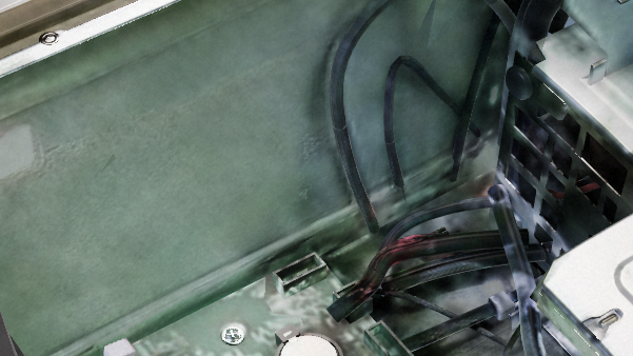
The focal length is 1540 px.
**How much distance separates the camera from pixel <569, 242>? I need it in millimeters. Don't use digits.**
Five hundred fourteen millimetres

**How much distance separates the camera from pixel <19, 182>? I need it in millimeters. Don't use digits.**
Four hundred thirty millimetres

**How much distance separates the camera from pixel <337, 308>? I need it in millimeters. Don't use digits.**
Five hundred ten millimetres

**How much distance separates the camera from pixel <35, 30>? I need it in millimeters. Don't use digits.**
Three hundred ninety-six millimetres

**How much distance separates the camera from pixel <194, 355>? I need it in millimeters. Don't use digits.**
Five hundred nine millimetres

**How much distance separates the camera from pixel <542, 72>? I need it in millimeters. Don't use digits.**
Four hundred eighty-five millimetres

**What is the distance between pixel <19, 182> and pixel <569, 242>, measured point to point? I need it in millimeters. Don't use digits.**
One hundred eighty-eight millimetres

